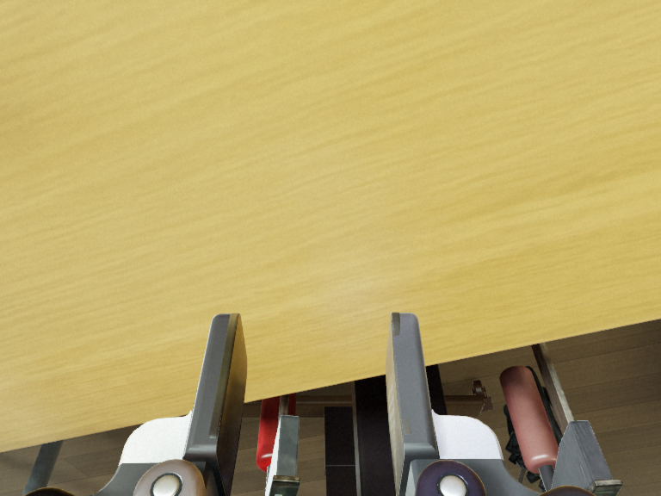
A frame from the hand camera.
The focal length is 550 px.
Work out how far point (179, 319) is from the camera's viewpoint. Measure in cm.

29.4

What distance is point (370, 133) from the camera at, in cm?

21.9

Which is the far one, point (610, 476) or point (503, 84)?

point (610, 476)

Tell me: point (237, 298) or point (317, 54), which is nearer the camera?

point (317, 54)

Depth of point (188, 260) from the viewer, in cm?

26.5

